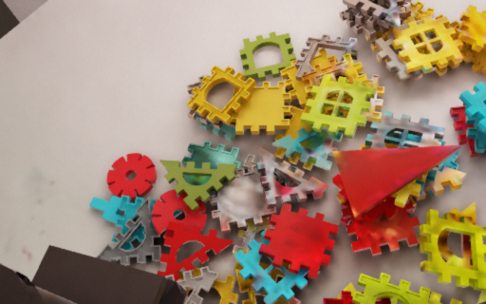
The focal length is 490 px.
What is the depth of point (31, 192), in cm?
45.0
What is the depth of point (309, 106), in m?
0.41
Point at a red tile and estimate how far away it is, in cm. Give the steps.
Position in the image: (286, 242)
Edge pixels: (266, 229), (332, 251)
Span in pixels = √((332 − 266)² + (251 − 229)²) = 70 px
Real span ≈ 5.1 cm
Distance from the camera = focal length × real span / span in pixels = 490 × 5.1 / 70 = 35.7 cm
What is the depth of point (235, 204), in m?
0.40
